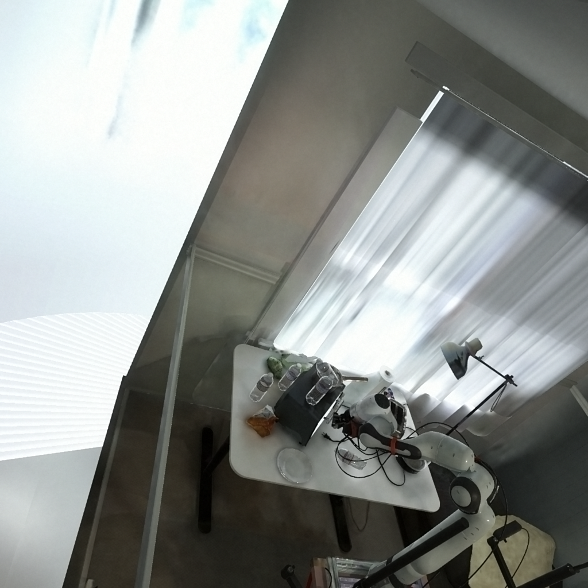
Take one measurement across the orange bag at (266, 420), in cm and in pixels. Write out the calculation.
True size ≈ 11.8 cm
Edge pixels: (255, 430), (274, 414)
Apparent size = √((274 − 255)² + (430 − 414)²) = 25 px
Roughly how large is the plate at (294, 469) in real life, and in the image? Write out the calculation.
True size ≈ 16.9 cm
Edge pixels: (282, 452), (309, 479)
Apparent size = √((309 − 282)² + (479 − 452)²) = 38 px
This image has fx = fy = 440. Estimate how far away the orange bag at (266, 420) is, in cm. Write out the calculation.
Depth = focal length × true size ÷ apparent size = 440 × 11.8 ÷ 25 = 207.7 cm
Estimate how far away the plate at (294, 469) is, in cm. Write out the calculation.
Depth = focal length × true size ÷ apparent size = 440 × 16.9 ÷ 38 = 195.7 cm
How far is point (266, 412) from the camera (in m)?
2.12
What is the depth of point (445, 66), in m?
1.73
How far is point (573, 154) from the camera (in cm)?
200.7
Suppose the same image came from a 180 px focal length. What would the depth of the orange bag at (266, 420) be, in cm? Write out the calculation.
Depth = focal length × true size ÷ apparent size = 180 × 11.8 ÷ 25 = 85.0 cm
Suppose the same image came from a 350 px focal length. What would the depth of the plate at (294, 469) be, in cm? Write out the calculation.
Depth = focal length × true size ÷ apparent size = 350 × 16.9 ÷ 38 = 155.7 cm
